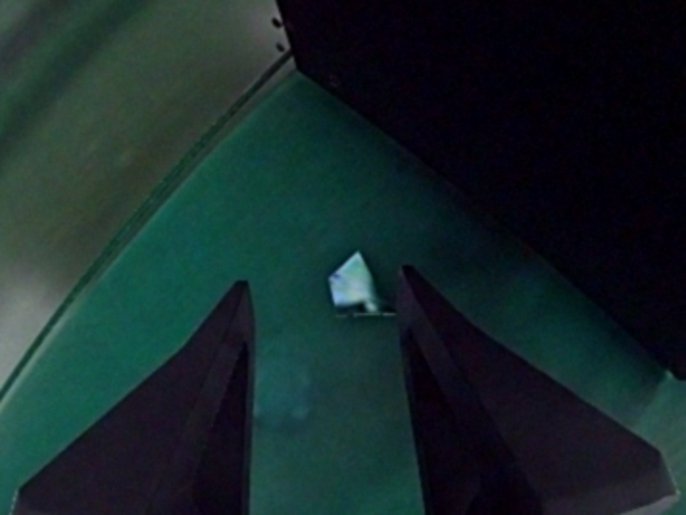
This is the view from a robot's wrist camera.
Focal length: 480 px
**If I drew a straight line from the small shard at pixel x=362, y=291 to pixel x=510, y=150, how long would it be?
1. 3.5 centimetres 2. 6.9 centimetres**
2.

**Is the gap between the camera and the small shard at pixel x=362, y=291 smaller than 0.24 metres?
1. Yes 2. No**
1.

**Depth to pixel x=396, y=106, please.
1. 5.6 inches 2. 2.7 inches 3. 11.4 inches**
1.

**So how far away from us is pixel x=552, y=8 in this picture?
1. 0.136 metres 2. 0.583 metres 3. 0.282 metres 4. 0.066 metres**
4.

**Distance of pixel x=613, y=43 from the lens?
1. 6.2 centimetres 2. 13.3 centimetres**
1.

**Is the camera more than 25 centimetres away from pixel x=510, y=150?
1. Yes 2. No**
2.

